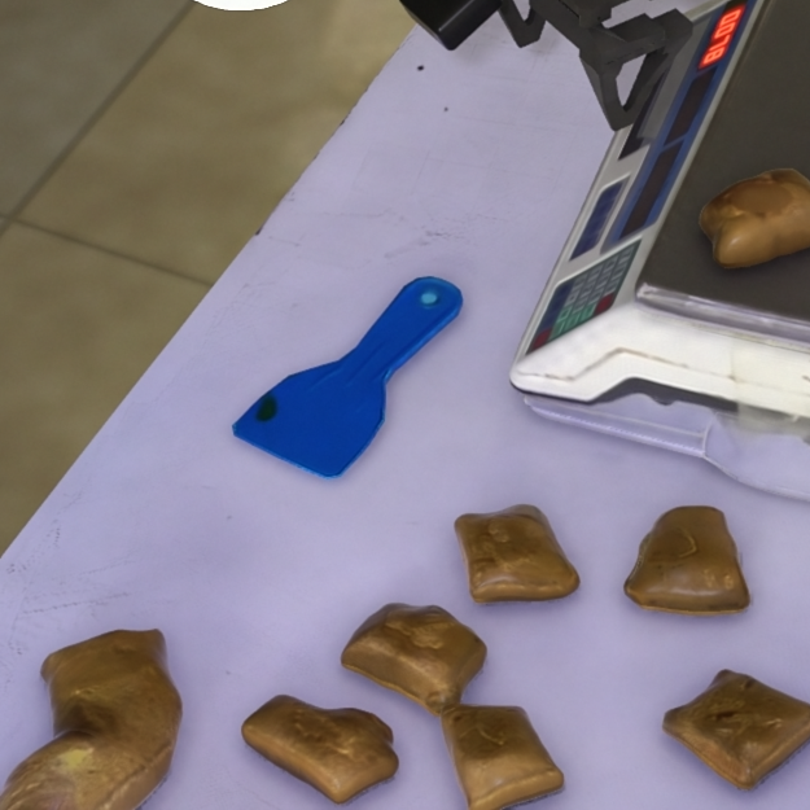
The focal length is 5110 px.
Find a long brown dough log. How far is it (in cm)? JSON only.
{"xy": [91, 686], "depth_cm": 276.8}
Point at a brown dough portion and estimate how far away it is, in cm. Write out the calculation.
Location: (760, 232)
Edge pixels: (754, 176), (783, 255)
Span in pixels = sqrt((783 - 754)^2 + (255 - 176)^2) = 84 px
Physical span ≈ 4.9 cm
Distance = focal length * physical span / span in pixels = 5110 * 4.9 / 84 = 298.1 cm
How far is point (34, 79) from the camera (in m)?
4.64
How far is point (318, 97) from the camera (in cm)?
463.7
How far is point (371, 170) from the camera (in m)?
3.14
